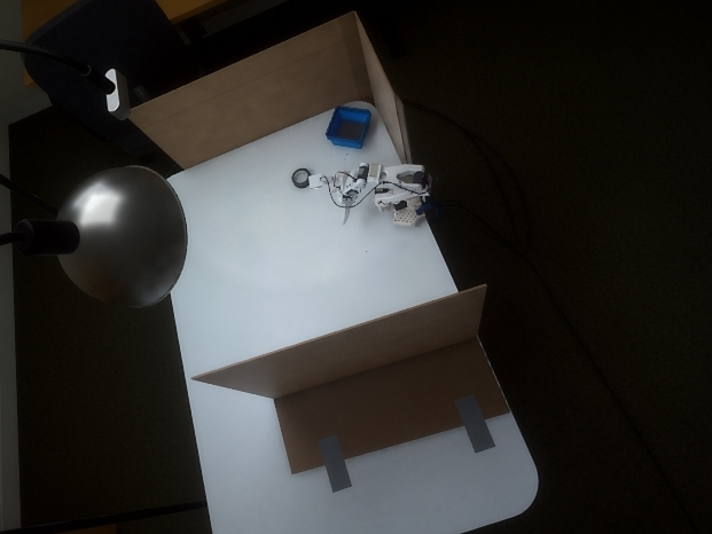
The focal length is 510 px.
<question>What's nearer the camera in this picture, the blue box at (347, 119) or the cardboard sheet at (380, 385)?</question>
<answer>cardboard sheet</answer>
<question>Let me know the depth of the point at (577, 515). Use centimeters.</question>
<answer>172</answer>
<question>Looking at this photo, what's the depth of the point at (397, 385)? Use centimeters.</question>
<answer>124</answer>
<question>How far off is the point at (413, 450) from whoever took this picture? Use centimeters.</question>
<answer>119</answer>
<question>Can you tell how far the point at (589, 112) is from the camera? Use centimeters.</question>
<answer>222</answer>
